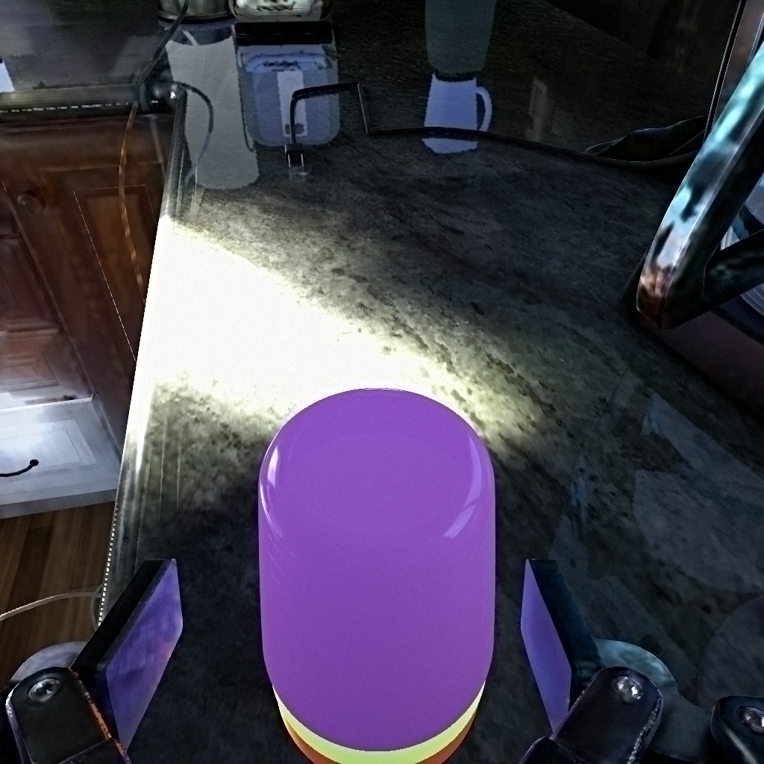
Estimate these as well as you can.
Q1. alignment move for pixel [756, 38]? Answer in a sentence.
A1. The alignment correction needed for pixel [756, 38] in the tool frame is 0.196 m right and 0.172 m up.

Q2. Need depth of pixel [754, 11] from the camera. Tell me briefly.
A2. The scene depth at pixel [754, 11] is 0.297 m.

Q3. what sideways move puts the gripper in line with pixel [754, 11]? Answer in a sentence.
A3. In the left-right direction, pixel [754, 11] is displaced from the claw by 0.193 m right.

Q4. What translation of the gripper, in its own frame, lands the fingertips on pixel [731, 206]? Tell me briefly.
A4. Go 0.157 m right, 0.091 m up and 0.126 m forward.

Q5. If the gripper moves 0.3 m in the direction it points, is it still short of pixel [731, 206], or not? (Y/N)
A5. N

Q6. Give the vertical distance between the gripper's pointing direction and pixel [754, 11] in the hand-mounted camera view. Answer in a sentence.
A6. According to the wrist camera, pixel [754, 11] sits relative to the claw's center line at 0.184 m up.

